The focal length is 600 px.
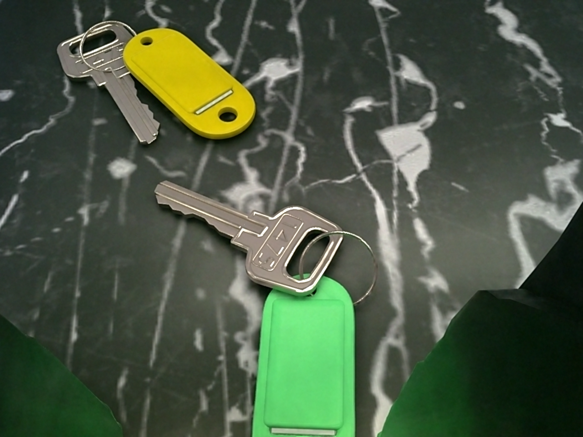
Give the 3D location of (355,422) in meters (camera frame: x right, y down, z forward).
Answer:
(0.014, 0.044, 0.131)

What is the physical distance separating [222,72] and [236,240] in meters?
0.059

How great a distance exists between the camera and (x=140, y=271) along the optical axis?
0.151m

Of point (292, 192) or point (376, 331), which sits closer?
point (376, 331)

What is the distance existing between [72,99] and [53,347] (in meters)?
0.079

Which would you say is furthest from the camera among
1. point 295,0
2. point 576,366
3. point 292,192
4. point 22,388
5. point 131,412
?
point 295,0

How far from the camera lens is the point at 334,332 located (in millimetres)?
136

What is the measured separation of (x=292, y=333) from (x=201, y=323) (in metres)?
0.023

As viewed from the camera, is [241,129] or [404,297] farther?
[241,129]

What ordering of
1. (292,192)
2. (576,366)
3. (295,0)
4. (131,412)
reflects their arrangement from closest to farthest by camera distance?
(576,366), (131,412), (292,192), (295,0)

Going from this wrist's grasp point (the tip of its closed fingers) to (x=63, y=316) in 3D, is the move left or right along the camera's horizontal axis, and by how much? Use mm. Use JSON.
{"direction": "left", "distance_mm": 48}

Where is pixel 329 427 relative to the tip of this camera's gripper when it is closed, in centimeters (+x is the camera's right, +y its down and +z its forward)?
(1.5, 1.5, 3.4)

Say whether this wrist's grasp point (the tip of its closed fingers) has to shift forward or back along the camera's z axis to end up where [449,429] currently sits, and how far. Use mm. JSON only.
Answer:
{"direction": "back", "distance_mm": 36}

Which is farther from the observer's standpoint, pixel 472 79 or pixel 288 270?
pixel 472 79

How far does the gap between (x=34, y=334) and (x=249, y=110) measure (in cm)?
8.2

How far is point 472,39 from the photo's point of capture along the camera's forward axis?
192 mm

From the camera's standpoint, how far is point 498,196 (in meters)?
0.161

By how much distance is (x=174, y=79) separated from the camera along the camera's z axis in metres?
0.178

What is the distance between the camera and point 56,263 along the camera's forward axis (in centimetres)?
15.3

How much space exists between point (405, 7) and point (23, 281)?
0.145m

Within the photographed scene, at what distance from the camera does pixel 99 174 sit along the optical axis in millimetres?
167

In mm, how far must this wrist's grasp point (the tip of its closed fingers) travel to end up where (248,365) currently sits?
47

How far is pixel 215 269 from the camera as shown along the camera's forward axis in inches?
5.94

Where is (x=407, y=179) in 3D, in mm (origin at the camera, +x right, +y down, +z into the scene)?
(32, -11, 164)

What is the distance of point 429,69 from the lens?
186mm

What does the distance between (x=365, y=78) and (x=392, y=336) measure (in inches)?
3.27

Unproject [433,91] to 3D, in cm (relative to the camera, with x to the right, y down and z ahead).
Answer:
(4.3, -3.8, 18.1)
